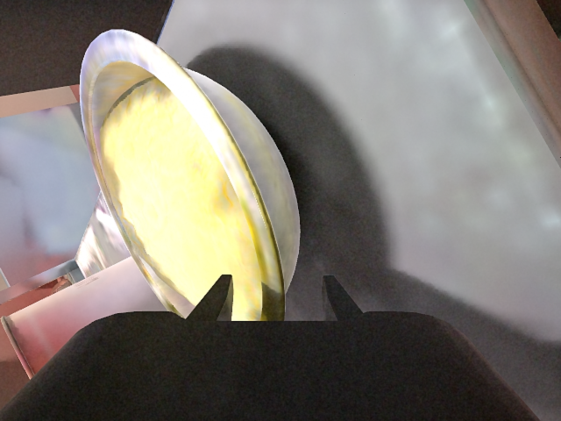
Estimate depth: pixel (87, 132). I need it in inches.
8.9 inches

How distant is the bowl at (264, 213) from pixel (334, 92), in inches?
2.2 inches

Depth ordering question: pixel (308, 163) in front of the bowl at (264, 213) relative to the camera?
no

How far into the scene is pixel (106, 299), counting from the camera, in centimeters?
30.0 centimeters

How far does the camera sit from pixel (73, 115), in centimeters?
161.1 centimeters

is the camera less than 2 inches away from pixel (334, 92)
no

